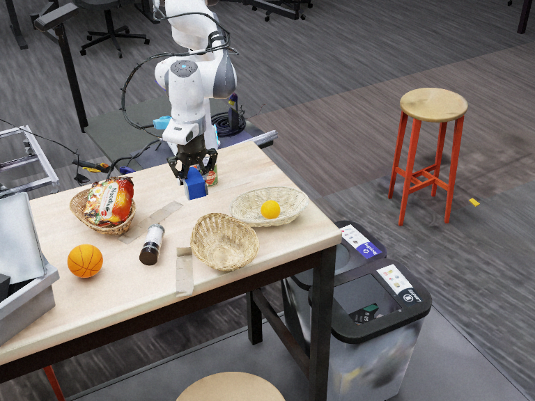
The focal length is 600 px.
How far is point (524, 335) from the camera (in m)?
2.66
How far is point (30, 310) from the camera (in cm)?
141.9
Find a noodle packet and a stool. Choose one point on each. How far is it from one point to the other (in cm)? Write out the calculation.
Noodle packet: pixel (117, 208), depth ~ 169.8 cm
Stool: pixel (428, 106), depth ~ 298.9 cm
Difference across the image ~ 132.2 cm
Depth difference = 298.9 - 169.8 = 129.1 cm
Straight-line distance = sqrt(difference across the image**2 + depth difference**2) = sqrt(132.2**2 + 129.1**2) = 184.8 cm
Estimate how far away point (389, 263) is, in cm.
225.8
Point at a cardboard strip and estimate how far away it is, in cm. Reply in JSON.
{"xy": [142, 230], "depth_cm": 172.5}
